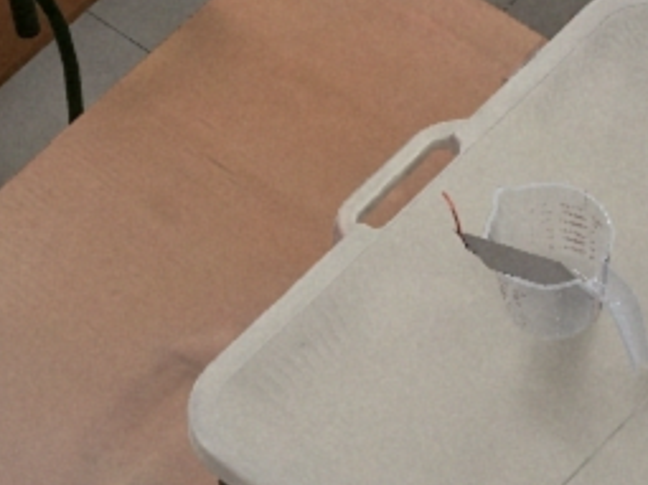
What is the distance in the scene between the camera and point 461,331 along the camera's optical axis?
125.38 inches

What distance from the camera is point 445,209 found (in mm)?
3252

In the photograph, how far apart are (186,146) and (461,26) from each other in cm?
25.6

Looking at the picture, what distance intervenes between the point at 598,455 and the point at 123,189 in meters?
0.617

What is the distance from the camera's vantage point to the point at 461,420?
3.138 m

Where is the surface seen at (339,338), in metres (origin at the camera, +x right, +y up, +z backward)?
(0.011, -0.071, -3.190)

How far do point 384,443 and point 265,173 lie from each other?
1.594 feet

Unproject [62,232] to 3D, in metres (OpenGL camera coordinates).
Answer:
(-0.214, 0.008, -3.547)

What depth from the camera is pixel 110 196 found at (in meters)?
3.565

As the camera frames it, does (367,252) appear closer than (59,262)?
Yes

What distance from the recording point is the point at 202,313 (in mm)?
3487

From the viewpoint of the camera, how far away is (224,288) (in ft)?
11.482

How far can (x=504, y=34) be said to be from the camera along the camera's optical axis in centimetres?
363.0

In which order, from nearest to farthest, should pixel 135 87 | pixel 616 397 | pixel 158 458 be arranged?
pixel 616 397, pixel 158 458, pixel 135 87

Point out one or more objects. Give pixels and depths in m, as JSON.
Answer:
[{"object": "metal plate", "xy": [514, 267], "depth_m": 3.109}]

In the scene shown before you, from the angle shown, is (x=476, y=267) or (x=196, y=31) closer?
(x=476, y=267)

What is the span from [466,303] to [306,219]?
36.1 centimetres

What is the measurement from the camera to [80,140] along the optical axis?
11.817ft
